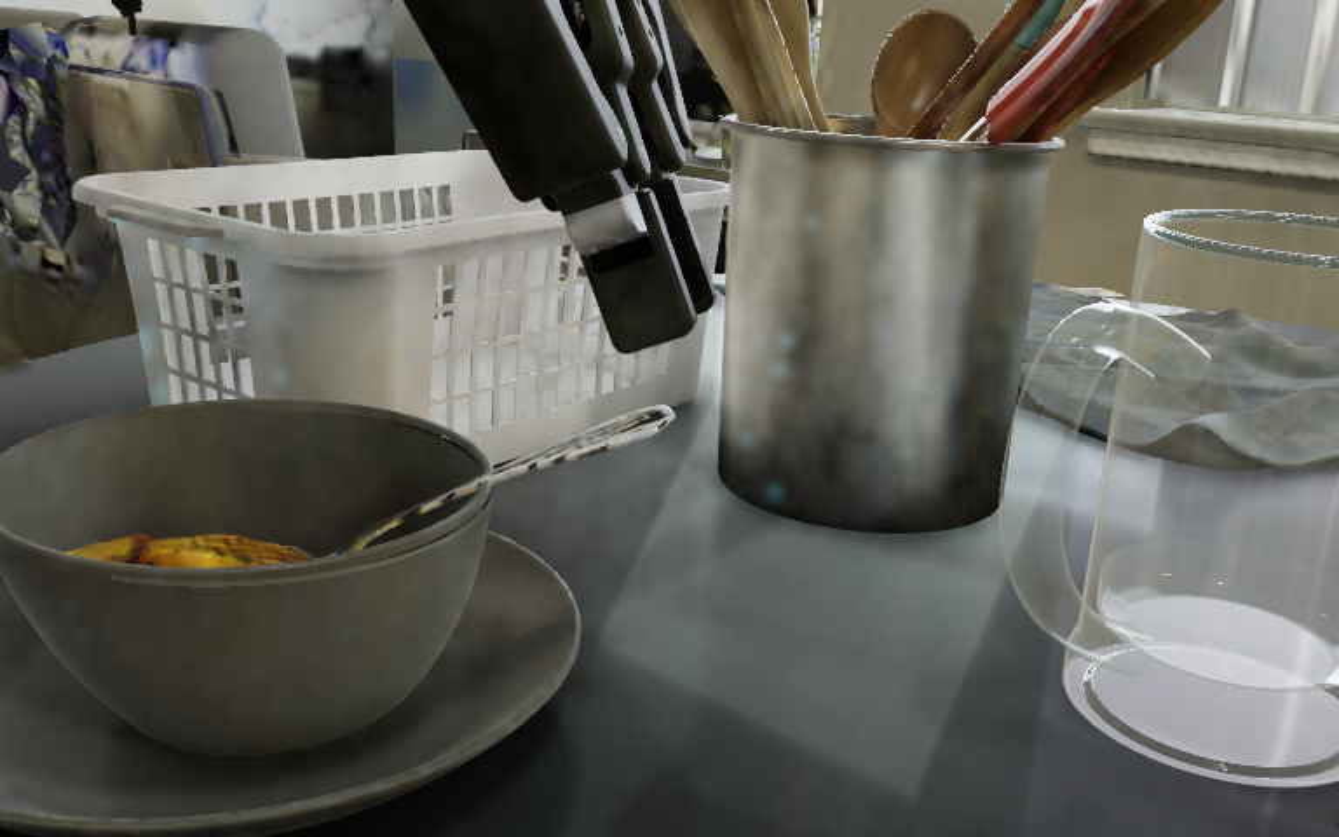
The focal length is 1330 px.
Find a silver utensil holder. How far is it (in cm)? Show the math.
Location: (811, 426)
Edge pixels: (847, 529), (892, 137)
Apparent size = sqrt((892 - 847)^2 + (529 - 137)^2) = 395 px
Physical size ≈ 15.8 cm
Depth = focal length * physical size / apparent size = 1330 * 15.8 / 395 = 53.2 cm
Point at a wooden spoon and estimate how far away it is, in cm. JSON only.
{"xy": [951, 95], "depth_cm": 56.9}
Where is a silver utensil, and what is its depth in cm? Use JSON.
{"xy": [633, 433], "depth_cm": 35.6}
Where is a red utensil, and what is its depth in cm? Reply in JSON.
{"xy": [1045, 79], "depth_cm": 46.9}
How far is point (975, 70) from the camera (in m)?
0.565
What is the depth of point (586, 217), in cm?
31.8
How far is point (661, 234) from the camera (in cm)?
32.9
